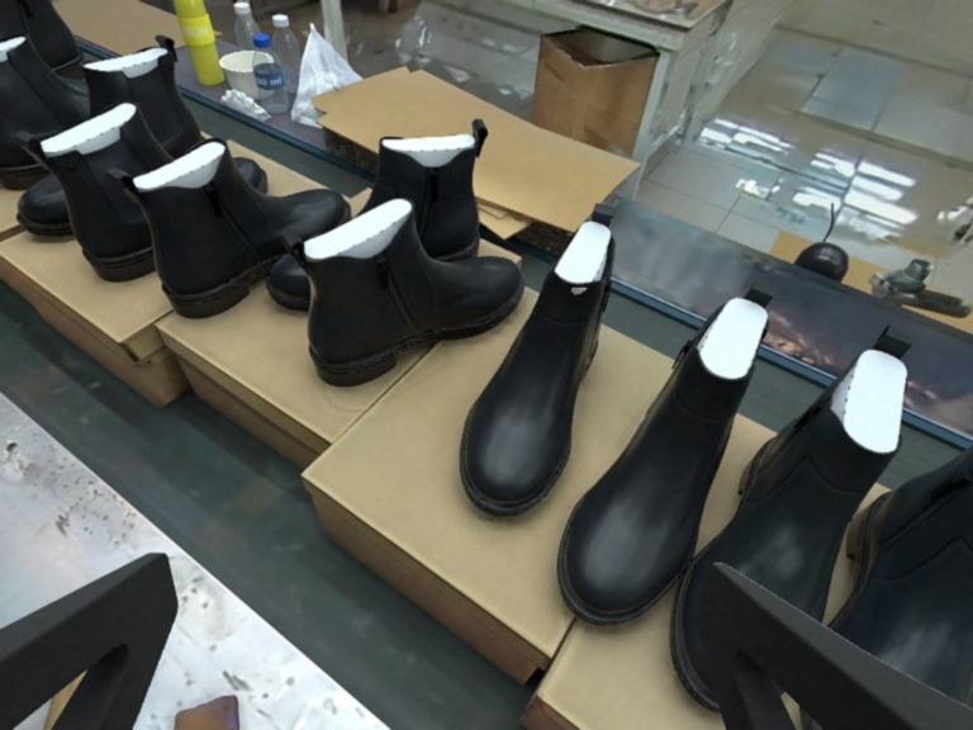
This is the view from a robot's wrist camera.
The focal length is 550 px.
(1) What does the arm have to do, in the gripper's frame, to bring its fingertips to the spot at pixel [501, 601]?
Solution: right: 27 mm, then down: 255 mm, then forward: 235 mm
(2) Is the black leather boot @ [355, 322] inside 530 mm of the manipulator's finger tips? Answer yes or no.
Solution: yes
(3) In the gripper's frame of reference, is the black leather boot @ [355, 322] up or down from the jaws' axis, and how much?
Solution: down: 83 mm
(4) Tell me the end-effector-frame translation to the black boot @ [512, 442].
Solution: right: 39 mm, then down: 161 mm, then forward: 311 mm
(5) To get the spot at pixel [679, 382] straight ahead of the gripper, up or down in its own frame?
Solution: down
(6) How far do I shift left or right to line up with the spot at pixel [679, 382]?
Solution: right: 161 mm
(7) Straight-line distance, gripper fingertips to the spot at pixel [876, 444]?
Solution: roughly 350 mm
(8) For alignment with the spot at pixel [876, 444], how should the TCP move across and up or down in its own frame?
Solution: right: 260 mm, then down: 104 mm
